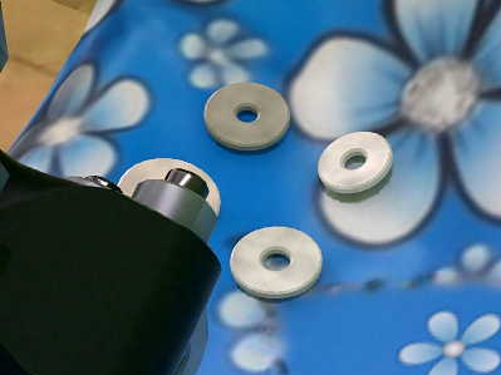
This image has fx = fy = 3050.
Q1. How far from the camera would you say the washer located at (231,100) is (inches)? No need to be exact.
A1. Somewhere near 22 inches.

